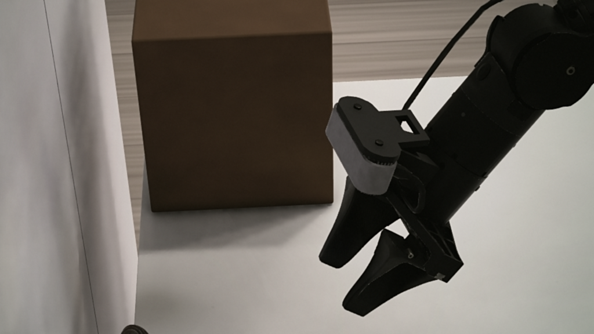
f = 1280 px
**Question:** How far off is the spot at pixel (559, 230) from whoever took this picture? A rough figure will do.
**Answer:** 135 cm

**Question:** Of the spot at pixel (173, 289) and the spot at pixel (380, 175), which lies nearer to the camera?
**Answer:** The spot at pixel (380, 175)

**Question:** Report the depth value at the spot at pixel (265, 229). A rough figure will do.
**Answer:** 137 cm

